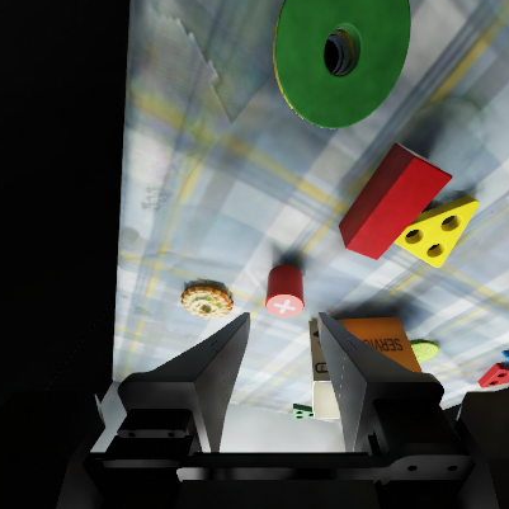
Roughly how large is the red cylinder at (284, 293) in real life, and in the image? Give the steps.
Actual size ≈ 3.9 cm
Edges: (284, 264), (284, 317)
Apparent size = 317 - 264 = 53 px
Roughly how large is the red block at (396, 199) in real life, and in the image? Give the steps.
Actual size ≈ 5.8 cm
Edges: (359, 253), (425, 157)
Apparent size = √((425 - 359)² + (253 - 157)²) = 116 px
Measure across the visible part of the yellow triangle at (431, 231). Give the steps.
Actual size ≈ 4.0 cm
Edges: (416, 256), (450, 202)
Apparent size = √((450 - 416)² + (256 - 202)²) = 64 px
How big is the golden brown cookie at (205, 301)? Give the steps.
Actual size ≈ 4.5 cm
Edges: (180, 301), (233, 301)
Apparent size = 233 - 180 = 53 px
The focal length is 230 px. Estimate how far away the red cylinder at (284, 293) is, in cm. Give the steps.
Depth = focal length · actual size / apparent size = 230 · 3.9 / 53 = 16.9 cm
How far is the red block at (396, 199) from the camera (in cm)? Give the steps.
Depth = focal length · actual size / apparent size = 230 · 5.8 / 116 = 11.5 cm
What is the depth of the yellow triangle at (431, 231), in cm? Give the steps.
Depth = focal length · actual size / apparent size = 230 · 4.0 / 64 = 14.4 cm
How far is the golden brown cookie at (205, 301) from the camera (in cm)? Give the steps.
Depth = focal length · actual size / apparent size = 230 · 4.5 / 53 = 19.5 cm
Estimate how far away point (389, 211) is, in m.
0.12
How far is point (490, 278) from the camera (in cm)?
18.7
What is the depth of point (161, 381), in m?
0.08
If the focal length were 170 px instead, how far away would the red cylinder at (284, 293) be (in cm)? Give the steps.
Depth = focal length · actual size / apparent size = 170 · 3.9 / 53 = 12.5 cm
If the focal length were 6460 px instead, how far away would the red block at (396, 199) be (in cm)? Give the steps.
Depth = focal length · actual size / apparent size = 6460 · 5.8 / 116 = 323.0 cm
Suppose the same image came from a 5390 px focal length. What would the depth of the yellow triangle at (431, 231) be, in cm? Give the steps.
Depth = focal length · actual size / apparent size = 5390 · 4.0 / 64 = 336.9 cm
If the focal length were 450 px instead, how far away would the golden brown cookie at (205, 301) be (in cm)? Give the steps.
Depth = focal length · actual size / apparent size = 450 · 4.5 / 53 = 38.2 cm
